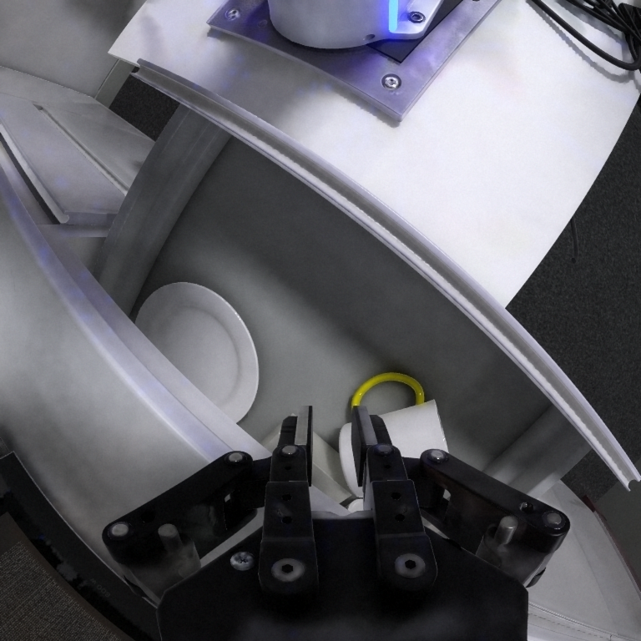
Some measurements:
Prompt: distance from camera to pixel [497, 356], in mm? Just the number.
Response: 303

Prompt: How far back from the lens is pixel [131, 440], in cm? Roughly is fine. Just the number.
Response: 18

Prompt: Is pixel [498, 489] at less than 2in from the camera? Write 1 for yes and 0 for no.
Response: 0

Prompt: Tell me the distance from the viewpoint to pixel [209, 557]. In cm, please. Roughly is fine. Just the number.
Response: 19

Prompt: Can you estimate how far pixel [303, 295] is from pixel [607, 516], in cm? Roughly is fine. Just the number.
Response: 184

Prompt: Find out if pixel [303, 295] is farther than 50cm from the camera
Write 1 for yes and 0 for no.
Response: 0

